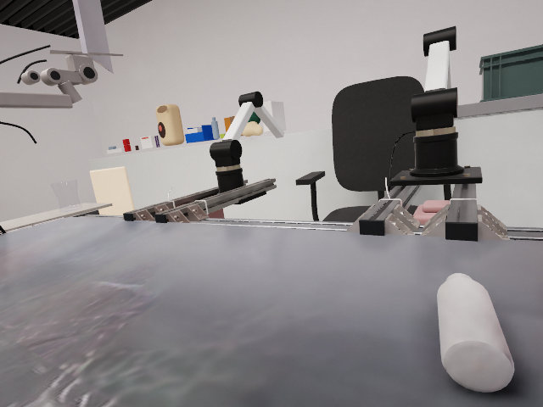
[request] When you look at this photo, can you tell me which of the two, the spot at pixel (62, 331) or the white bottle at pixel (470, 323), is positioned farther away from the camera that took it?
[reply] The spot at pixel (62, 331).
[request] Depth to the drinking glass at pixel (64, 198), please.
[reply] 0.89 m.
[request] i need the depth for the spot at pixel (141, 295)
[reply] 0.31 m.
